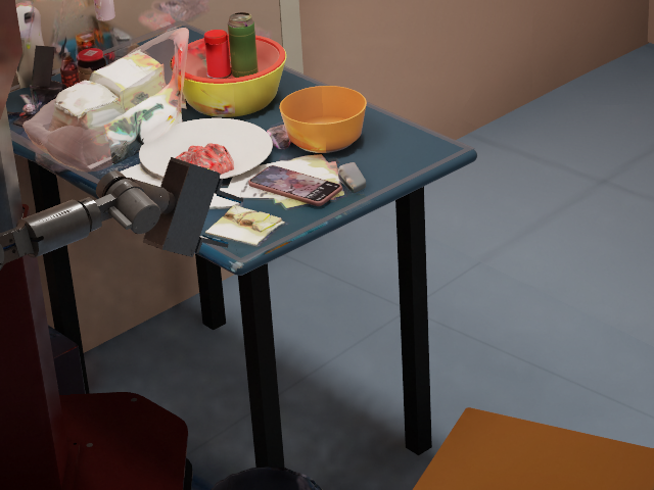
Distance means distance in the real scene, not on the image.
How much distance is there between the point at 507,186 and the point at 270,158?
58.31 inches

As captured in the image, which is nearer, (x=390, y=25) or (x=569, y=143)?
(x=390, y=25)

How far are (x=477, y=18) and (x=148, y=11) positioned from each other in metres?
1.24

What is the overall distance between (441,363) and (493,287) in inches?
13.71

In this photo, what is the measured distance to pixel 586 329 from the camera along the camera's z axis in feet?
13.54

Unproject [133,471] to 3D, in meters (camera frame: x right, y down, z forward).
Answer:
(-0.355, 0.415, 3.236)

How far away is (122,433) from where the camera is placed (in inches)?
131.42

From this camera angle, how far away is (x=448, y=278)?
4353 millimetres

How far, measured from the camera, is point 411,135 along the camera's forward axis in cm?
343.3

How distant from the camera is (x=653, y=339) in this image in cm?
407.5

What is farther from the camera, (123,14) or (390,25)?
(390,25)

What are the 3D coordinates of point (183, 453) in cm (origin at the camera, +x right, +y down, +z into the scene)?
(-26.6, 38.7, 327.3)

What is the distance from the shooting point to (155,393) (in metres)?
4.00

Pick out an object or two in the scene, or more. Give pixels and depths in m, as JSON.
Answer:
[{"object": "smartphone", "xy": [275, 183], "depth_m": 3.266}, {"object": "orange bowl", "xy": [306, 123], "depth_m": 3.333}, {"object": "translucent container", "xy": [123, 131], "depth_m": 3.386}, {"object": "green can", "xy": [238, 45], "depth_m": 3.539}, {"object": "yellow basin", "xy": [241, 99], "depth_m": 3.505}]

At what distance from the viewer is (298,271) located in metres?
4.42

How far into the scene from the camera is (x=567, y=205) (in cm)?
463.0

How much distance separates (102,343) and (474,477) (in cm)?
119.1

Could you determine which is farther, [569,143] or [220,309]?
[569,143]
